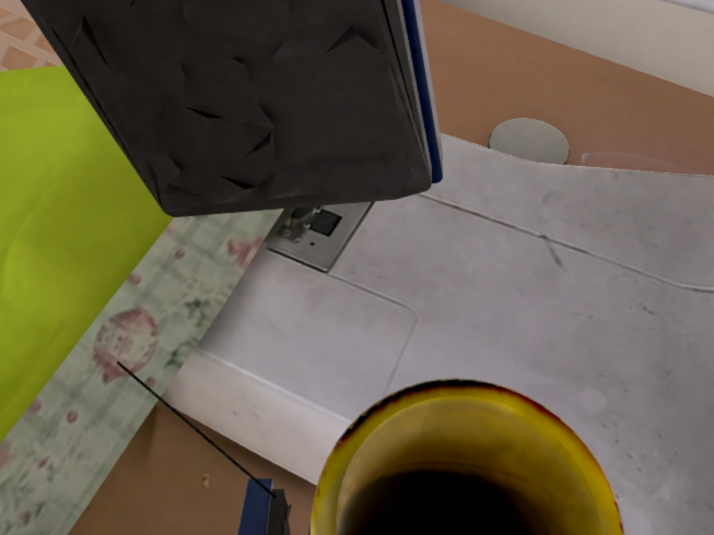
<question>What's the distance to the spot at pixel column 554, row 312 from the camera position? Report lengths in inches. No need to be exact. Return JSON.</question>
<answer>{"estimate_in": 9}</answer>
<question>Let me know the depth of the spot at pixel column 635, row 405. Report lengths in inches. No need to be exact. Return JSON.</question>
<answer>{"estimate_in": 8}</answer>
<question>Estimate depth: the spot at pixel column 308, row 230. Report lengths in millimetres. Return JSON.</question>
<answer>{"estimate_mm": 252}</answer>
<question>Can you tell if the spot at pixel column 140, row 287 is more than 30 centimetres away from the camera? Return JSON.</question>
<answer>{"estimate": false}</answer>
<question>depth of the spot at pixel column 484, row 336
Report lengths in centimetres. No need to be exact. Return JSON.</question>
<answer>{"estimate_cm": 22}</answer>
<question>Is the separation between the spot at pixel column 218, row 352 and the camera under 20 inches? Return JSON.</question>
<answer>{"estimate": true}</answer>
